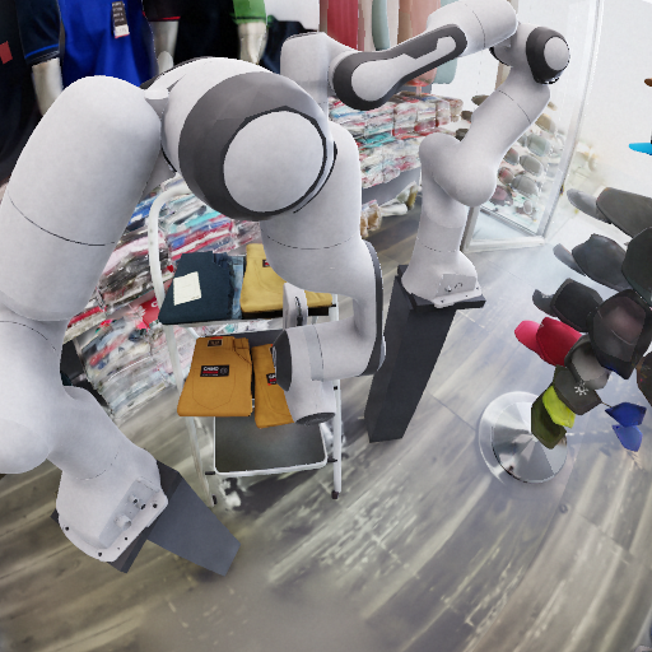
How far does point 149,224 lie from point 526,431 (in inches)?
64.78

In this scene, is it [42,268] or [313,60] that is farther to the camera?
[313,60]

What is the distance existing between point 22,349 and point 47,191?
0.17 metres

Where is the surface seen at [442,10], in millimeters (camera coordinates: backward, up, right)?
(-434, 550, 223)

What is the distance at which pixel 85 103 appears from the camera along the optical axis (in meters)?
0.15

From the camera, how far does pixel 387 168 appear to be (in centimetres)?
196.9

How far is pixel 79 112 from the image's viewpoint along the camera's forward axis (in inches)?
6.11

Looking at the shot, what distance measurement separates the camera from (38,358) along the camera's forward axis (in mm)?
260

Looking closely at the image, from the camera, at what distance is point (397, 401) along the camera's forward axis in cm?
120.7

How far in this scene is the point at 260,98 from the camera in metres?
0.17

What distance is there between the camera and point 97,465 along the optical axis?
1.237 feet

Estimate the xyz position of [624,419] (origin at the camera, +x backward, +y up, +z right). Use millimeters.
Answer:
(-878, -334, 997)

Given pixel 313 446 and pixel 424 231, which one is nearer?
pixel 424 231

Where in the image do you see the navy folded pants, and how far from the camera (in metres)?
(206, 288), 0.835 metres

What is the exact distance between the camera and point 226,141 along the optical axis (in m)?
0.17

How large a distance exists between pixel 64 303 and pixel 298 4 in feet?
4.63

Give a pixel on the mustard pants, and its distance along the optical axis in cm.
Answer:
(226, 385), 93.8 cm

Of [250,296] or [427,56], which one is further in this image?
[250,296]

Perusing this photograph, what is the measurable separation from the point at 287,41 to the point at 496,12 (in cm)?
39.2
